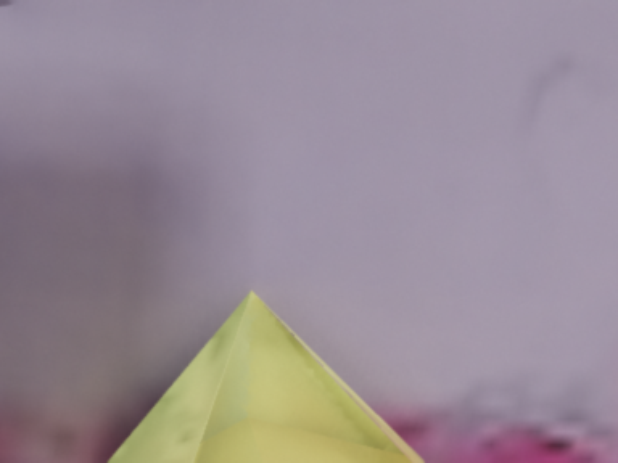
Q: please estimate depth for the point at column 145, row 438
Roughly is fine.
A: I'd say 0.11 meters.
Q: Could you estimate how far the point at column 137, row 444 is from the camera? Roughly is fine.
A: Around 0.11 meters.
Q: What distance is the point at column 316, row 368 from the camera at? Roughly is fine.
A: It's about 0.12 meters away.
Q: What is the depth value of the point at column 255, row 422? Roughly is fine.
A: About 0.12 meters from the camera.
Q: How far off is the point at column 277, row 365 from the point at column 243, row 425? Roughly is fine.
A: About 0.01 meters.
Q: please estimate depth for the point at column 266, row 431
Roughly is fine.
A: Close to 0.12 meters.
Q: the camera and the point at column 277, row 365 less than 0.29 meters apart?
A: yes
Q: Camera distance of the point at column 243, row 425? Roughly is fine.
A: The camera is 0.12 meters from the point at column 243, row 425.
